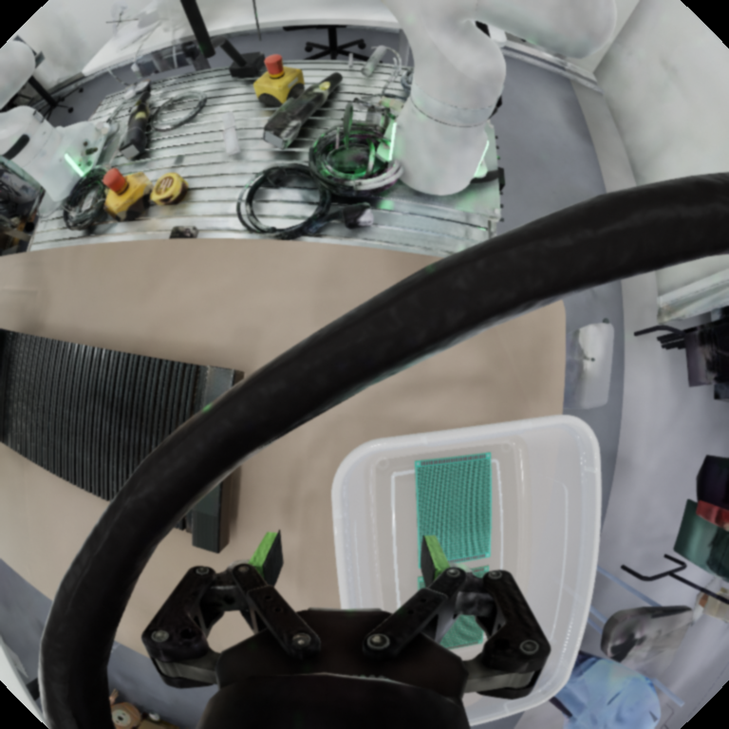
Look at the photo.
The emergency stop button located at (289, 84) and the tape measure located at (172, 193) sit about 30.7 cm from each other.
Seen from the camera, the spot at pixel (378, 118) lies at a depth of 50.5 cm.
The z-distance from the camera to the tape measure located at (172, 193) is 45.7 cm.
Of the spot at pixel (196, 378) and the spot at pixel (667, 422), the one farther from the camera is the spot at pixel (667, 422).
As for the emergency stop button located at (289, 84) and the spot at pixel (640, 311), the farther away is the spot at pixel (640, 311).
The segment joining the spot at pixel (196, 378) and the spot at pixel (640, 311) has a length of 186.2 cm.
Comparing how far the spot at pixel (668, 298) and the spot at pixel (291, 249) are from the camera, the nearer is the spot at pixel (291, 249).
The spot at pixel (559, 318) is at a depth of 33.7 cm.
